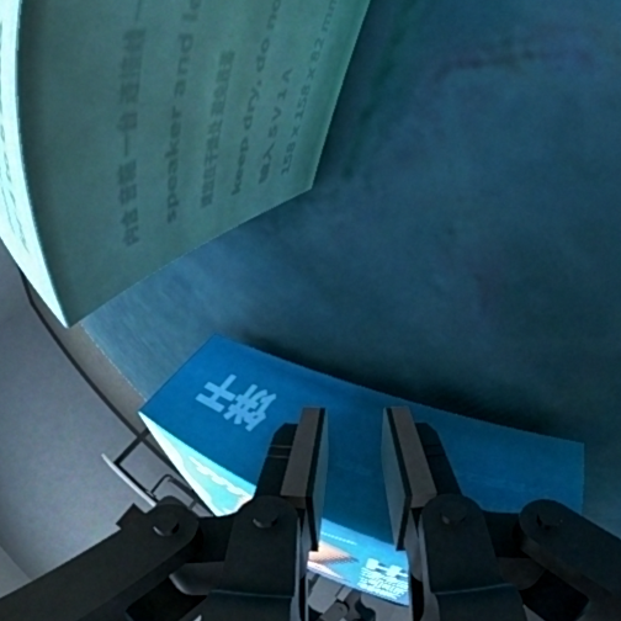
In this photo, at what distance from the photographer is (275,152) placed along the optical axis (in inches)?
2.95

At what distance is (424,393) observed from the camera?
13.0cm

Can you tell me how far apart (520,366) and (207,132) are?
115 millimetres

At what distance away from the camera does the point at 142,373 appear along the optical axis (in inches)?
11.90

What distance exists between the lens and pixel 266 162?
0.075m

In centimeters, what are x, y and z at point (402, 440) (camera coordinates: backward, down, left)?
(-7.7, 3.2, -2.2)

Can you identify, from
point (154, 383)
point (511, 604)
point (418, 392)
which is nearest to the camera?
point (511, 604)

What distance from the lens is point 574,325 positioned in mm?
83

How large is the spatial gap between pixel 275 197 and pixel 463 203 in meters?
0.052

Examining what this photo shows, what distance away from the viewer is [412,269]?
0.103 m

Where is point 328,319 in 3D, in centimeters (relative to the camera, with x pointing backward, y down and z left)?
(-13.3, 0.4, -0.7)

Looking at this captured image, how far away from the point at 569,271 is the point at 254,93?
0.092 m

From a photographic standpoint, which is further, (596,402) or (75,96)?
(596,402)

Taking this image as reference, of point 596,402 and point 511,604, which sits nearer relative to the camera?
point 511,604

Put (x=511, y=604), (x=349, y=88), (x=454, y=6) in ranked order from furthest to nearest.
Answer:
1. (x=349, y=88)
2. (x=454, y=6)
3. (x=511, y=604)

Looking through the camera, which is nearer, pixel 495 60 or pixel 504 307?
pixel 495 60

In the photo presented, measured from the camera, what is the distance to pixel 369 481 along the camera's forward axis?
95mm

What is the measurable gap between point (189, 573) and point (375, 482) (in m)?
0.063

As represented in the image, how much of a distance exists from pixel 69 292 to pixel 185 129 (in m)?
0.032

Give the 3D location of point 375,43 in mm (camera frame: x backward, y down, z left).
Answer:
(-69, -70, -15)

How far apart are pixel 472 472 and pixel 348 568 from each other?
0.081 metres

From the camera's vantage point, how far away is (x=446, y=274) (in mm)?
97

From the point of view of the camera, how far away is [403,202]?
0.092m
